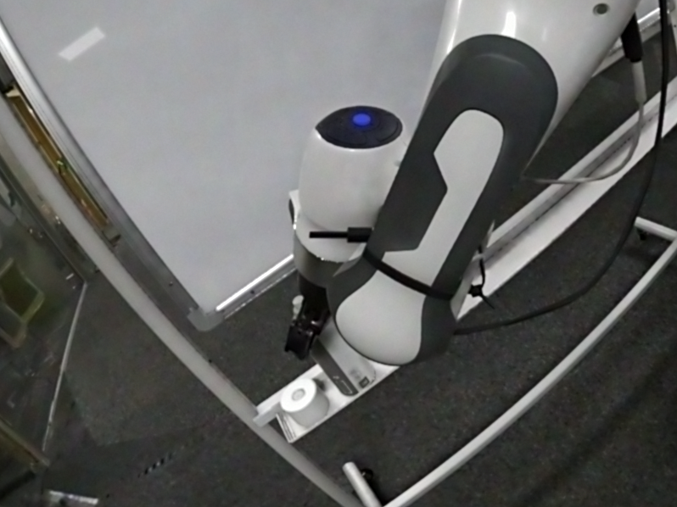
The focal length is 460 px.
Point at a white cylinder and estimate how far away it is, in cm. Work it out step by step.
Pixel: (314, 409)
Edge pixels: (290, 417), (319, 387)
Apparent span = sqrt((319 - 290)^2 + (417 - 387)^2) = 42 px
Actual span ≈ 6.3 cm
Depth = focal length * actual span / apparent span = 460 * 6.3 / 42 = 69.0 cm
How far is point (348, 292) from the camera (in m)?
0.312
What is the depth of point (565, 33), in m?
0.186
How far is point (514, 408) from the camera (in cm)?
100.0
